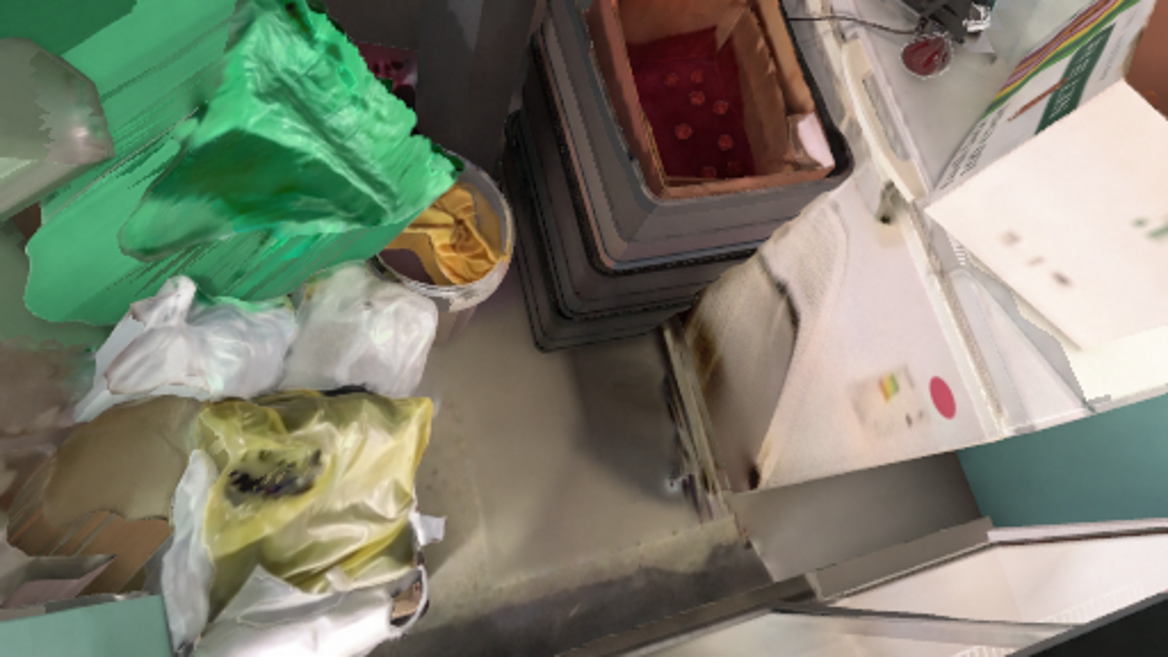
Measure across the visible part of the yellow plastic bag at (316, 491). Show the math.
Physical size ≈ 35.9 cm
Opposite edges: (315, 390), (318, 611)
Apparent size = √((318 − 315)² + (611 − 390)²) = 221 px
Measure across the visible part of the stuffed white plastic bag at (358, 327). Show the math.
Physical size ≈ 24.1 cm
Opposite edges: (294, 324), (435, 332)
Apparent size = √((435 − 294)² + (332 − 324)²) = 141 px
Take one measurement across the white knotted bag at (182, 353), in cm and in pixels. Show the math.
Physical size ≈ 17.9 cm
Opposite edges: (172, 278), (189, 396)
Apparent size = √((189 − 172)² + (396 − 278)²) = 119 px
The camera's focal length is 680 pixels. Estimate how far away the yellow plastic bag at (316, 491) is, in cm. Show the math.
Distance = focal length × physical size / apparent size = 680 × 35.9 / 221 = 110.5 cm
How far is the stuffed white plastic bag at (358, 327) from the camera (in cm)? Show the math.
Distance = focal length × physical size / apparent size = 680 × 24.1 / 141 = 116.2 cm
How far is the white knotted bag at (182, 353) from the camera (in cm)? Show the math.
Distance = focal length × physical size / apparent size = 680 × 17.9 / 119 = 102.3 cm
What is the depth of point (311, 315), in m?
1.18
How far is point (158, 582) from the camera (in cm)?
104.5
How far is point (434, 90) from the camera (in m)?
1.38
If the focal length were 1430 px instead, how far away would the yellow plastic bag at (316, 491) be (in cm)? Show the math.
Distance = focal length × physical size / apparent size = 1430 × 35.9 / 221 = 232.3 cm
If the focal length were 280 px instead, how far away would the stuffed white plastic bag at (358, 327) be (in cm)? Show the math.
Distance = focal length × physical size / apparent size = 280 × 24.1 / 141 = 47.9 cm
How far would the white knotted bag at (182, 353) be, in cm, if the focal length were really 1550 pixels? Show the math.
Distance = focal length × physical size / apparent size = 1550 × 17.9 / 119 = 233.2 cm
